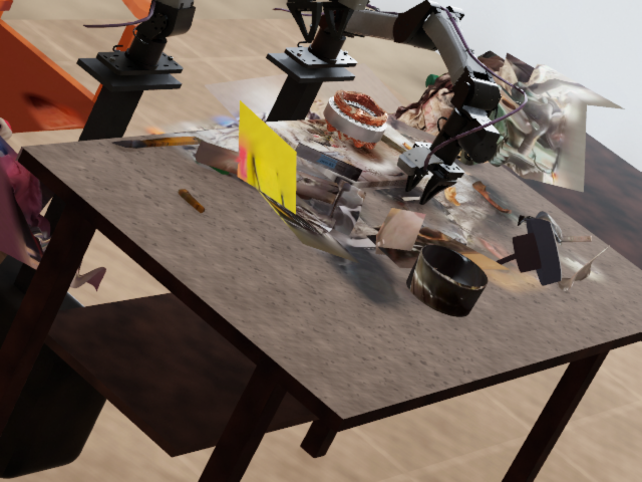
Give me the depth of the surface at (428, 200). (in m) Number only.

4.49

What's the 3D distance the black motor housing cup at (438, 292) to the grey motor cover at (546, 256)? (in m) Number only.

0.35

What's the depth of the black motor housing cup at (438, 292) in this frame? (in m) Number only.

4.05

